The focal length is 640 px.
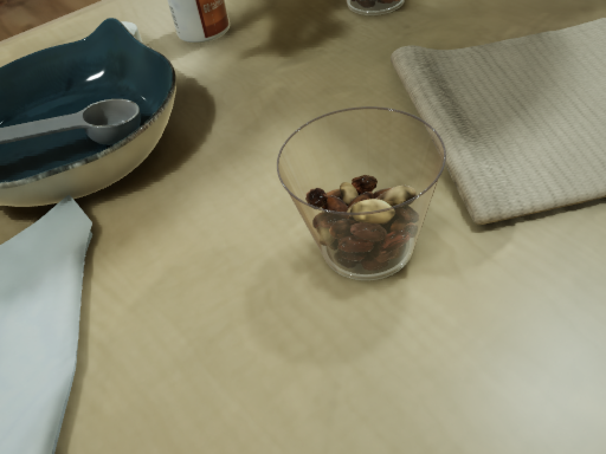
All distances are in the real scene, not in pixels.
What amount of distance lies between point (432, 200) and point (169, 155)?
0.196 meters

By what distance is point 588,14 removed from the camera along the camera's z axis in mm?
538

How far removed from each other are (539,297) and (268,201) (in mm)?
177

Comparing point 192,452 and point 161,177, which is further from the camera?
point 161,177

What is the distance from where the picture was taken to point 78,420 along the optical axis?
1.057ft

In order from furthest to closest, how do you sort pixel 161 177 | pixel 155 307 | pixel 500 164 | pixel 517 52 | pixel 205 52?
1. pixel 205 52
2. pixel 517 52
3. pixel 161 177
4. pixel 500 164
5. pixel 155 307

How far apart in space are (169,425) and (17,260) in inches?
6.37

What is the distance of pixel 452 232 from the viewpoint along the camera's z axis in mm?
381

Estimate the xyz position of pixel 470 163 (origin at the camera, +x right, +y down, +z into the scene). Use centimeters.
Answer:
(10.4, -3.9, 40.0)

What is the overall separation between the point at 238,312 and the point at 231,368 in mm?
36

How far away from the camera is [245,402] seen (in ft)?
1.040

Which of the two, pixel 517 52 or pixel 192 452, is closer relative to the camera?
pixel 192 452

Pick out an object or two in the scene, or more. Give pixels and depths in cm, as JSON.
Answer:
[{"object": "cashew", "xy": [350, 193], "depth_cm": 37.2}, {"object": "clear cup", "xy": [347, 248], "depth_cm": 33.4}, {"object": "dried fruit", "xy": [367, 183], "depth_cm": 37.5}, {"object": "measuring spoon", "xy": [111, 120], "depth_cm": 49.6}]

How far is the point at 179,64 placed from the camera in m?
0.570

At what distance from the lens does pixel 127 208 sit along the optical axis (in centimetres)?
43.6

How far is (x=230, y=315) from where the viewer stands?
1.174 feet

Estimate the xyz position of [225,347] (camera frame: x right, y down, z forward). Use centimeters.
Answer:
(-4.1, 6.4, 34.3)

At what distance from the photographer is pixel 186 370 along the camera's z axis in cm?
33.5
